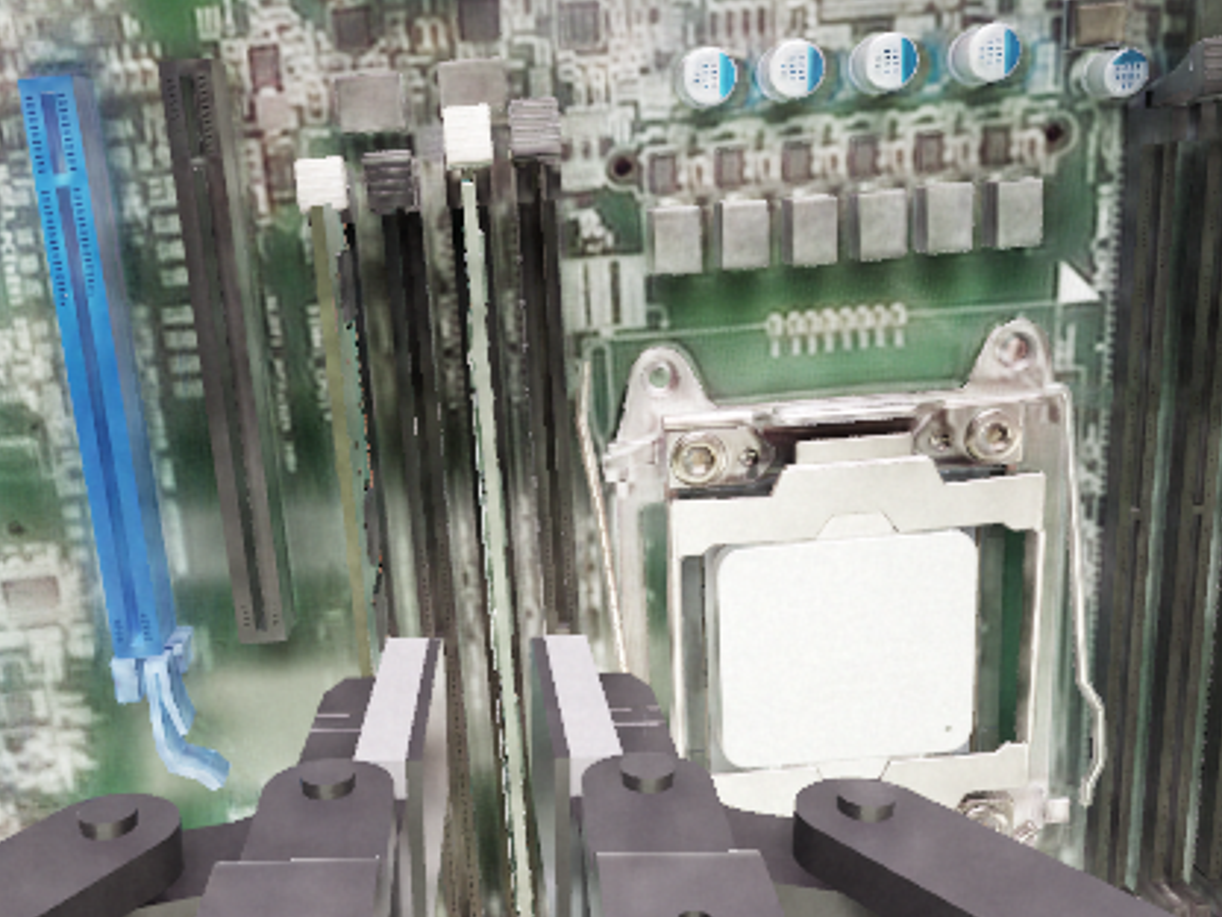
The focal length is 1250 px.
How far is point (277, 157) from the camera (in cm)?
19.0
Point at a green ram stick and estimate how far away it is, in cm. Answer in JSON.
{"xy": [503, 642], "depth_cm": 17.7}
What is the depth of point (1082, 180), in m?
0.193
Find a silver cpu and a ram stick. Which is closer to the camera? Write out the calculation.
Silver cpu: pixel (850, 639), depth: about 20.4 cm
Ram stick: pixel (345, 362), depth: about 17.4 cm
Depths: 17.4 < 20.4
Answer: ram stick
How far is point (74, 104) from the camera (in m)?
0.178
